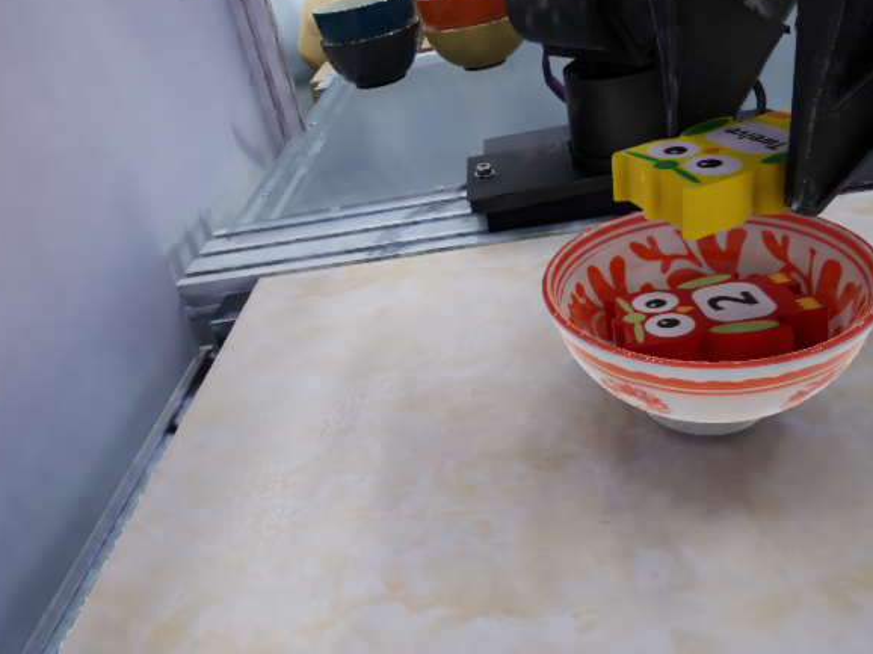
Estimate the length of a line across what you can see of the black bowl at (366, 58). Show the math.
Real size ≈ 10.2 cm
Opposite edges: (332, 67), (418, 46)
Size in the image = √((418 − 332)² + (67 − 46)²) = 89 px
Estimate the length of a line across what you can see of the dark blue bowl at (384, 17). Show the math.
Real size ≈ 11.3 cm
Opposite edges: (317, 27), (413, 3)
Size in the image = √((413 − 317)² + (27 − 3)²) = 99 px
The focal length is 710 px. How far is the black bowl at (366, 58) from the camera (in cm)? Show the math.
Distance = focal length × real size ÷ size in the image = 710 × 10.2 ÷ 89 = 81.4 cm
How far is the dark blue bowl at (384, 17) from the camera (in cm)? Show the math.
Distance = focal length × real size ÷ size in the image = 710 × 11.3 ÷ 99 = 81.0 cm
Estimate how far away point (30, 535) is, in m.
0.336
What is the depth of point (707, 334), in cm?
24.9
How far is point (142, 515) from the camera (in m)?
0.306
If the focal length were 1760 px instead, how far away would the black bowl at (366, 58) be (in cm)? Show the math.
Distance = focal length × real size ÷ size in the image = 1760 × 10.2 ÷ 89 = 201.7 cm
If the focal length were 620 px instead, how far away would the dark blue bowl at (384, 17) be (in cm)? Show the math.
Distance = focal length × real size ÷ size in the image = 620 × 11.3 ÷ 99 = 70.8 cm
